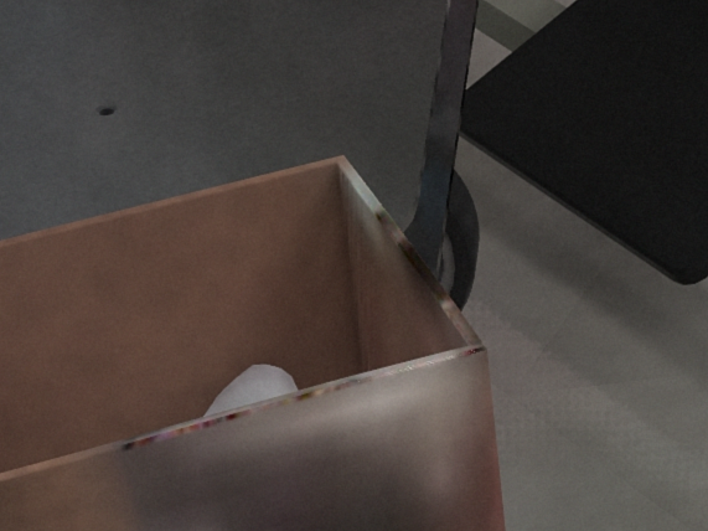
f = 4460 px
Q1. Give me the range from the camera to the surface at [293, 263].
A: 2.37 m B: 3.54 m
A1. A

Q2. Please report the distance between the lens and the surface at [463, 135].
A: 5.40 m B: 3.10 m C: 1.78 m
A2. B

Q3. From the viewpoint of this shot, is the surface at [205, 230] under 3.3 m away?
A: No B: Yes
A3. B

Q4. The surface at [87, 513] and the surface at [217, 120]: which is further from the camera?
A: the surface at [217, 120] B: the surface at [87, 513]
A4. A

Q5. Is the surface at [254, 386] more in the foreground than the surface at [163, 37]?
A: No B: Yes
A5. B

